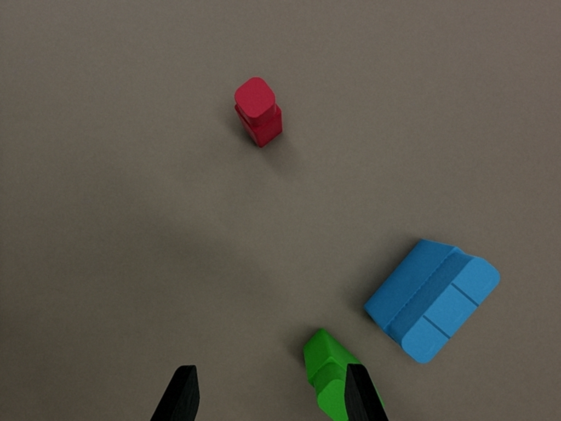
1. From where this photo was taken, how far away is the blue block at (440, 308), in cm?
14.0
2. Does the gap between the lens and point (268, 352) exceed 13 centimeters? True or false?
True
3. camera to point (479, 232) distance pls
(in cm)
19.3
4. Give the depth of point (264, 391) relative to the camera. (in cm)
19.9
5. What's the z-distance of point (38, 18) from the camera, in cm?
20.4
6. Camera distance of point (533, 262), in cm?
19.2
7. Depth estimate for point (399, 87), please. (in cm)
19.5
